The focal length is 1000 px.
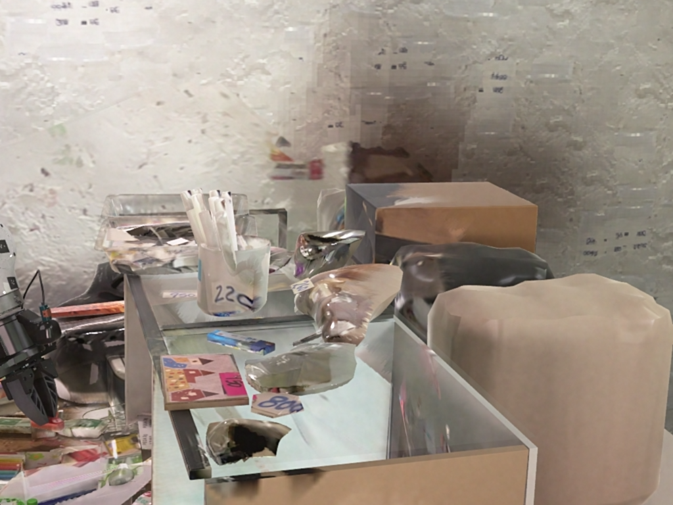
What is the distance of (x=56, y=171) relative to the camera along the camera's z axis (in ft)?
6.726

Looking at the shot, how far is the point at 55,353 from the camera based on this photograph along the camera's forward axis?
1.655 meters

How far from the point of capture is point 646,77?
237.6cm

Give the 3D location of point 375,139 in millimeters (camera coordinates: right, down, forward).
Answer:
(87, -253, 2224)

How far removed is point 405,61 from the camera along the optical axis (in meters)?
2.201

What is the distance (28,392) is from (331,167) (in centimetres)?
98.4

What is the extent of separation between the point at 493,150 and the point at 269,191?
0.536 meters

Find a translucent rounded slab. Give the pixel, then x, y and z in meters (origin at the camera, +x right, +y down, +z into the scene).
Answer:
[334, 368], at (-0.002, 0.111, 0.952)

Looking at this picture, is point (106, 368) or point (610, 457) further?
point (106, 368)

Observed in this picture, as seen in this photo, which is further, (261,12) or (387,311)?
(261,12)

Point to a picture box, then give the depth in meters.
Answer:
(183, 381), 0.927 meters

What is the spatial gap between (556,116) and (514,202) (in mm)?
813

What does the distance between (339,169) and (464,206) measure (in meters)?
0.706

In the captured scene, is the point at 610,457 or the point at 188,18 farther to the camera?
the point at 188,18

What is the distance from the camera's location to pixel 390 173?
2254 millimetres

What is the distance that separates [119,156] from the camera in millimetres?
2078

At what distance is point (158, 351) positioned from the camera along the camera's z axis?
1022mm

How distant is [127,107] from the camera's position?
81.06 inches

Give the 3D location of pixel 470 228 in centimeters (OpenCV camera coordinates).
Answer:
(21.0, -3.7, 155.6)
